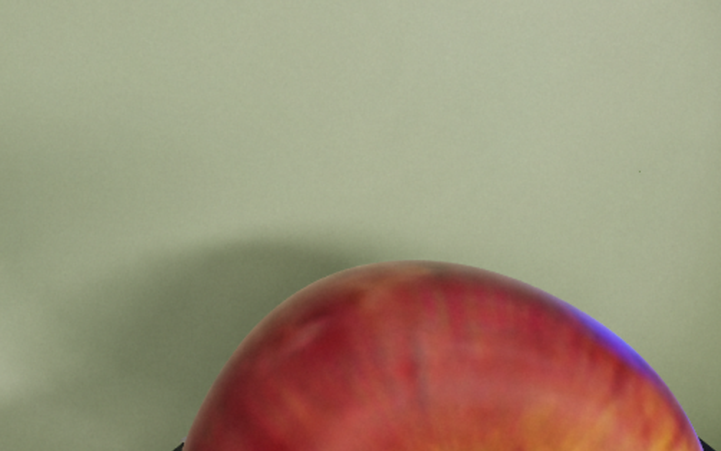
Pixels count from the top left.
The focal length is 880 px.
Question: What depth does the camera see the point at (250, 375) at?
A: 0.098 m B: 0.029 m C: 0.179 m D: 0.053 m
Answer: A

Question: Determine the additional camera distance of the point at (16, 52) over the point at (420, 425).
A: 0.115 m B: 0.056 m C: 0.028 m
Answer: B

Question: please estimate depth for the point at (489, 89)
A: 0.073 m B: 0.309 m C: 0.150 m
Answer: C

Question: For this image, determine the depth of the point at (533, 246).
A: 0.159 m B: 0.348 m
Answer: A

